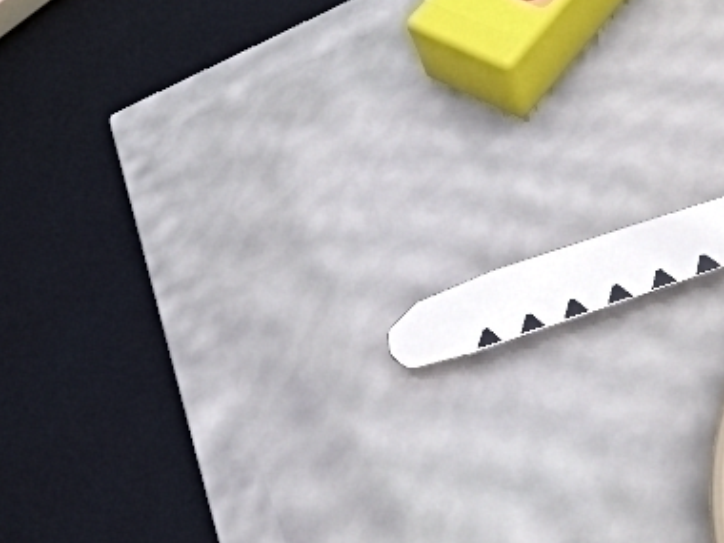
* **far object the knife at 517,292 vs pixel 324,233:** Pixel 324,233.
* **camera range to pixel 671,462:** 0.186 m.
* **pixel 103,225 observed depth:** 0.274 m.
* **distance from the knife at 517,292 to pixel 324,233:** 0.055 m.
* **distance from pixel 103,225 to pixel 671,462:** 0.161 m.
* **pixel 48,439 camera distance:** 0.243 m.
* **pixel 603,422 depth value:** 0.196 m.
